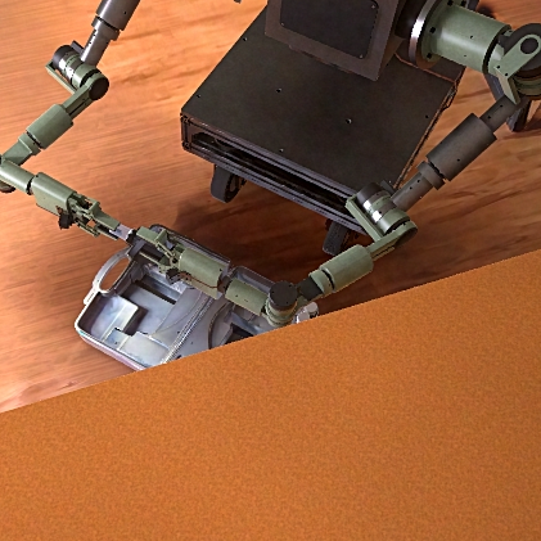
Ranking pixel (30, 3) and pixel (410, 118) by depth, the farther comes out as pixel (30, 3).
The direct distance between pixel (30, 3) and pixel (102, 271) works out to 1.16 metres.
Measured point to point, pixel (397, 26) and pixel (537, 265) are 0.67 metres apart.
Between pixel (136, 210) and pixel (410, 118), the distance is 0.78 metres.
Pixel (162, 298) has a depth from the camera of 1.74 metres.
